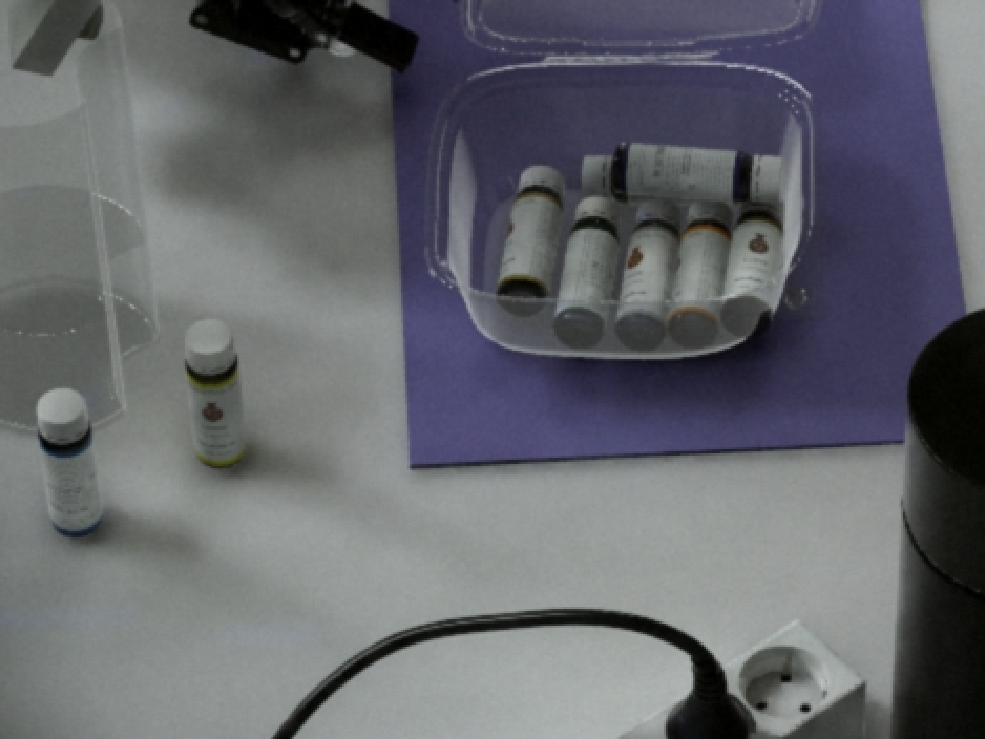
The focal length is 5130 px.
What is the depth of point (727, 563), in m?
2.281
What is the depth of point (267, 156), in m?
2.447
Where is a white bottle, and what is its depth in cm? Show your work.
Position in the image: (599, 236)
Edges: (565, 256), (615, 264)
Span in pixels = sqrt((615 - 565)^2 + (264 - 256)^2) = 51 px
True span: about 2.3 cm
Distance = focal length * true span / span in pixels = 5130 * 2.3 / 51 = 231.4 cm
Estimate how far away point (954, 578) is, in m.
1.968
